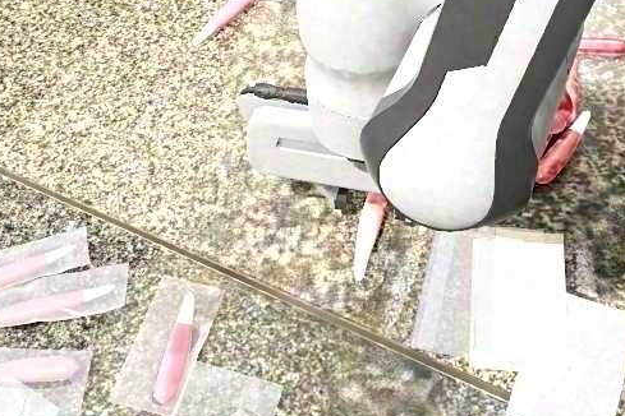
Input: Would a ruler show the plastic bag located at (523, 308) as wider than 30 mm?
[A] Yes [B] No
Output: A
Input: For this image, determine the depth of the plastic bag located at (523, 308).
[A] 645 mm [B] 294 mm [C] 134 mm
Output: A
